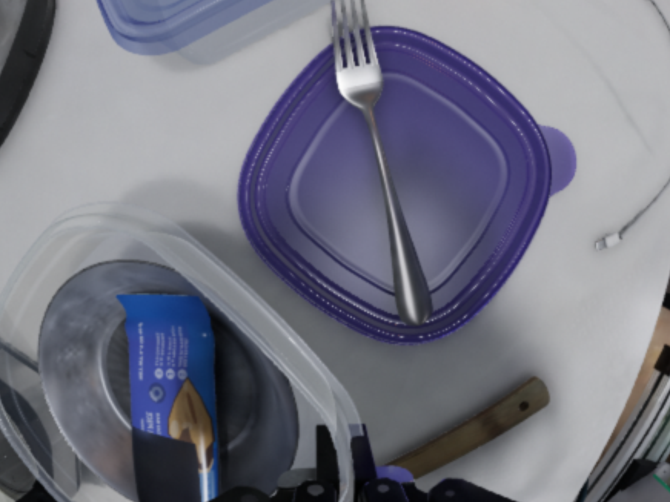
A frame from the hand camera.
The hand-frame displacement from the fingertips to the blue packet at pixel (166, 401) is eight centimetres to the left, one centimetre up and two centimetres forward.
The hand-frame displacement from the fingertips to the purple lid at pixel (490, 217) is nine centimetres to the right, nine centimetres up and eight centimetres forward.
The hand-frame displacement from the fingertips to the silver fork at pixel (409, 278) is four centimetres to the right, five centimetres up and eight centimetres forward.
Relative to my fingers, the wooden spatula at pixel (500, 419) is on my right.
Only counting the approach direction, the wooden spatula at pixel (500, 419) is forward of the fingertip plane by seven centimetres.
